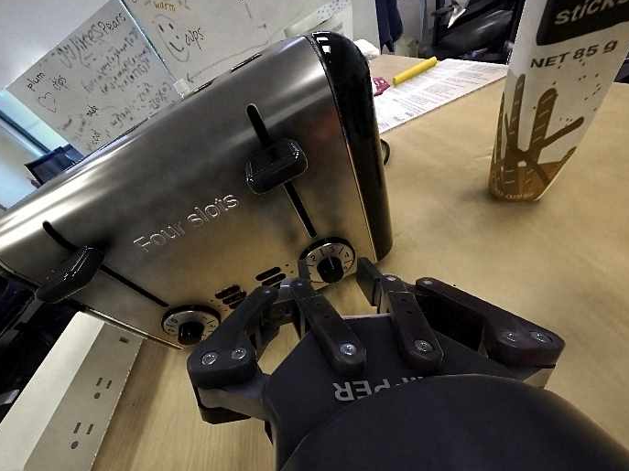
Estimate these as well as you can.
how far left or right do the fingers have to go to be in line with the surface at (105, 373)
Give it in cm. Left by 23.7 centimetres.
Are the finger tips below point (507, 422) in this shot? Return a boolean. False.
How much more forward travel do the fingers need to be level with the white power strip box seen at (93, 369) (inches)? 1.0 inches.
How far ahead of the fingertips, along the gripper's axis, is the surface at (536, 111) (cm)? 2.1 centimetres.
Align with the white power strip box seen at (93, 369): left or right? Left.
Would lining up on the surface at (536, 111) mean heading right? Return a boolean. True
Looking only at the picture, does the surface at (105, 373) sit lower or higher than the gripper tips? Lower.
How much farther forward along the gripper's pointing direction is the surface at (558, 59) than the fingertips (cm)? 0.9 centimetres.
